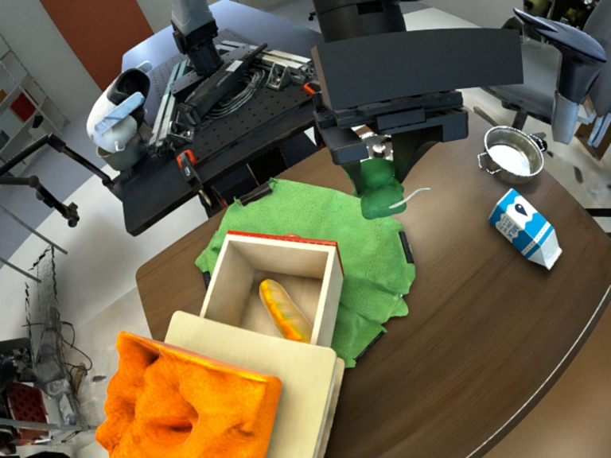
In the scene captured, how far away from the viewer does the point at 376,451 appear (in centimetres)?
23.4

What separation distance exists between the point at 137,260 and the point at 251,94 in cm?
119.8

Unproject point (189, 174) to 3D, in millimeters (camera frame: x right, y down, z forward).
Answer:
(-174, -82, 407)

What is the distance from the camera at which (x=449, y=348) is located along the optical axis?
0.888 ft

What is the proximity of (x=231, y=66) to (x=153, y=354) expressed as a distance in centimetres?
53.1

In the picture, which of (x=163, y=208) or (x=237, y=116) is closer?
(x=163, y=208)

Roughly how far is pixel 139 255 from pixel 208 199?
114.5cm

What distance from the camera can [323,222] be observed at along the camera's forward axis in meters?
0.374

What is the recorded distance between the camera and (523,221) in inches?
10.94

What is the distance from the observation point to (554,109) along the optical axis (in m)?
0.568

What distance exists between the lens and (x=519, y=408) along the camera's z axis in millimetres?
215

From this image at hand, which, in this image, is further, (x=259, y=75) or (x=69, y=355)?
(x=69, y=355)

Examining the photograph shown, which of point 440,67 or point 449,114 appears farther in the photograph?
point 449,114

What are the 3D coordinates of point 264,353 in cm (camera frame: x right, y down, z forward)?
(-3.1, 9.4, 20.5)

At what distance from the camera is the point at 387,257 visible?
13.04 inches

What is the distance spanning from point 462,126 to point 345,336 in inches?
9.42

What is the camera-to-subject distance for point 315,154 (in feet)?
1.442
